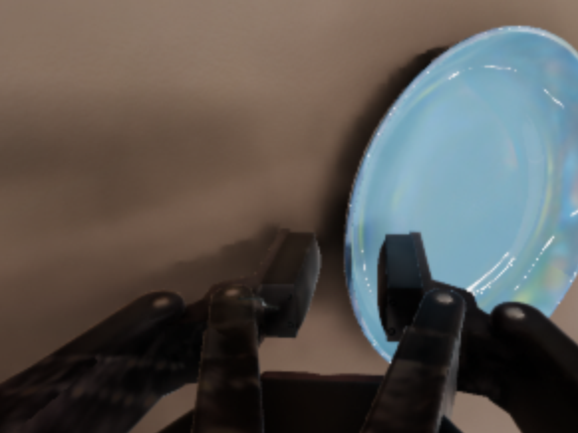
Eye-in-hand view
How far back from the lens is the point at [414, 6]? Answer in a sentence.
The depth is 18.3 cm.
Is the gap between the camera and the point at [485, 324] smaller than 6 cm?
no
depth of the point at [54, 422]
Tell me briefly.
9.6 cm, roughly.
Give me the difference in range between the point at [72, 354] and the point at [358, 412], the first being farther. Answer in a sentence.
The point at [72, 354] sits 2.2 cm further back.
